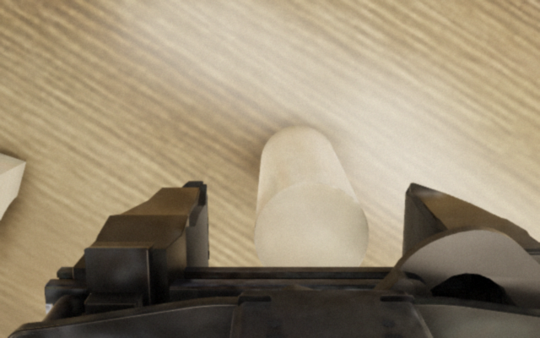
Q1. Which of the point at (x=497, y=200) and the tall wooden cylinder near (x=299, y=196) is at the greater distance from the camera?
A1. The point at (x=497, y=200).

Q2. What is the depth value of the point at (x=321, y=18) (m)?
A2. 0.233 m.

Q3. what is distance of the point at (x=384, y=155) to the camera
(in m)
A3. 0.245 m.

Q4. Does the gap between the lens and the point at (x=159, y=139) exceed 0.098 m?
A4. Yes.

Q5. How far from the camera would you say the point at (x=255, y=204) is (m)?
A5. 0.250 m.

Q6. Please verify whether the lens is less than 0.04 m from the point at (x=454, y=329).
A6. No.

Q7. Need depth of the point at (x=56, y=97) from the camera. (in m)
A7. 0.240 m.

